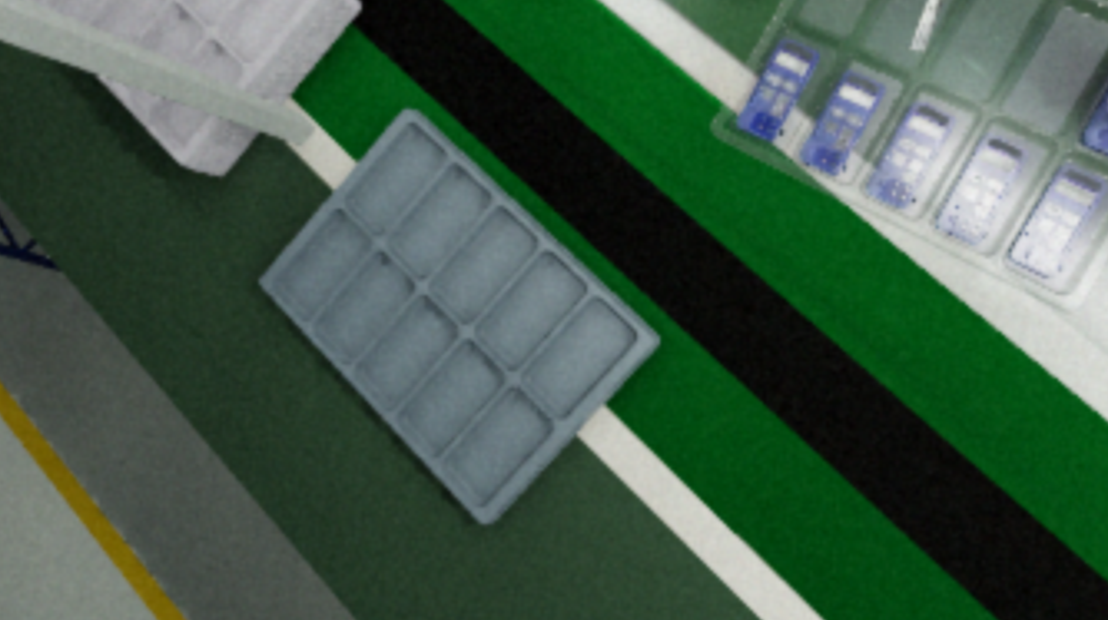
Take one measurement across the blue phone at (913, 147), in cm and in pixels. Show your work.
Physical size ≈ 12.9 cm
Opposite edges: (885, 201), (935, 107)
Size in pixels = √((935 - 885)² + (201 - 107)²) = 106 px
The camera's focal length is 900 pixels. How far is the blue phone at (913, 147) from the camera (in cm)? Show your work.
Distance from the camera = focal length × physical size / size in pixels = 900 × 12.9 / 106 = 109.5 cm
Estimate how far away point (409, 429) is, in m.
1.240
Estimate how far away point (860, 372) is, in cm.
110.4
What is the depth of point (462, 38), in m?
1.288
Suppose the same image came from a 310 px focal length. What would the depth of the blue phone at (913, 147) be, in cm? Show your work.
Distance from the camera = focal length × physical size / size in pixels = 310 × 12.9 / 106 = 37.7 cm
